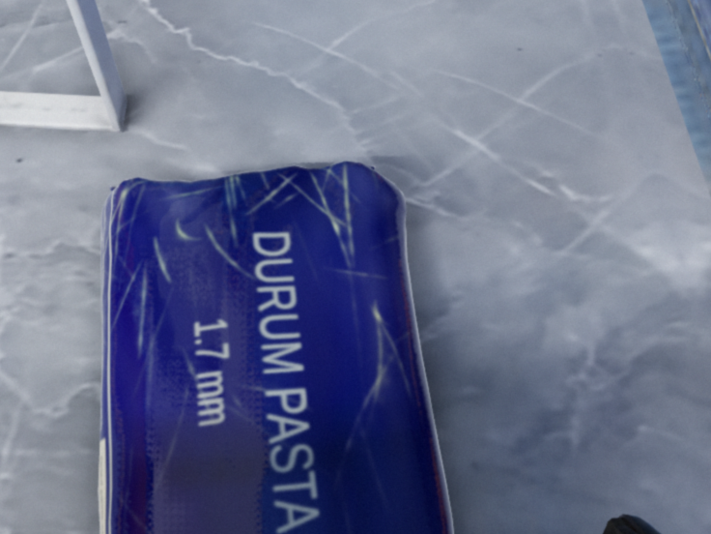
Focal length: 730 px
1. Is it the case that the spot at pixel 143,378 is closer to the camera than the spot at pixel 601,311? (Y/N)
Y
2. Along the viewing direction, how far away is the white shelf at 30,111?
208 millimeters
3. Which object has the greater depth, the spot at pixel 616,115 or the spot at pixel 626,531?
the spot at pixel 616,115
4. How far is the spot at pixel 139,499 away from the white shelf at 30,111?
126 millimeters
